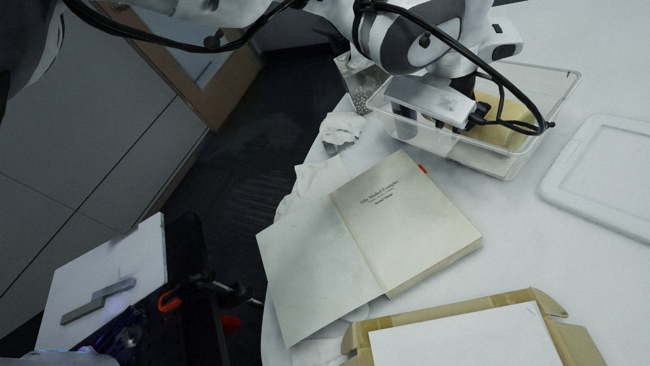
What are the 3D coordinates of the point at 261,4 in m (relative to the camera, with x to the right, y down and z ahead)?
(-0.053, -0.150, 0.250)

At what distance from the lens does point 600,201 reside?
0.460 meters

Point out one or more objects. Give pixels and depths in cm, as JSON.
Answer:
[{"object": "book", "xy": [328, 247], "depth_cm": 55.6}, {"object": "crumpled white tissue", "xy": [334, 122], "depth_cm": 74.6}]

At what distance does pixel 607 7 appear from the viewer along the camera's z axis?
0.691 meters

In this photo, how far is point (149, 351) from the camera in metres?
0.453

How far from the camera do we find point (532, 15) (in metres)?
0.774

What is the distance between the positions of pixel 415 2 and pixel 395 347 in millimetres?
426

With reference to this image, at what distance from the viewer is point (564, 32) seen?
698 mm

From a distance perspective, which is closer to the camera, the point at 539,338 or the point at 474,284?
the point at 539,338

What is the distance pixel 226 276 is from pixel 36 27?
159.9 centimetres

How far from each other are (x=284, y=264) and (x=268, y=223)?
3.772 feet

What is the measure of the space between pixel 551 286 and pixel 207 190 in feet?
6.688

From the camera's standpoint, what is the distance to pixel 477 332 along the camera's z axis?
0.377 meters

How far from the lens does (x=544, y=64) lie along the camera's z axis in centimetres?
66.6

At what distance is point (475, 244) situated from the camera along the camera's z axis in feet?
1.574

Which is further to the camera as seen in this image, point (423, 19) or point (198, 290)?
point (198, 290)

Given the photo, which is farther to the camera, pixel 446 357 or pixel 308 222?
pixel 308 222

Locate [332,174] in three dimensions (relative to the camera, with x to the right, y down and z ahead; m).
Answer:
(0.018, -0.021, 0.719)
